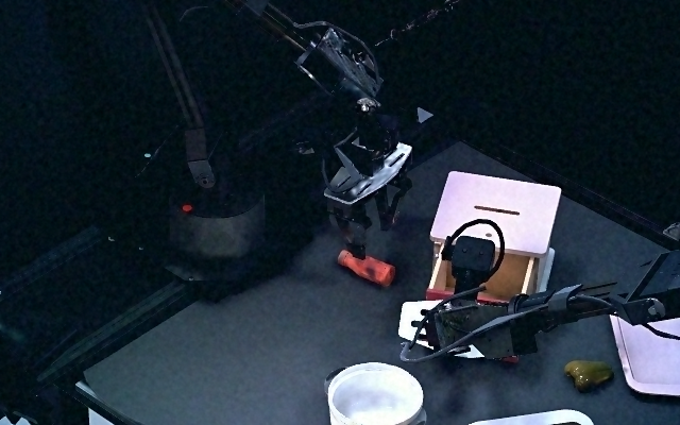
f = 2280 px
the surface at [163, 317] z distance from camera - 294 centimeters
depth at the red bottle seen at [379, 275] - 298 centimeters
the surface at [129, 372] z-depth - 285 centimeters
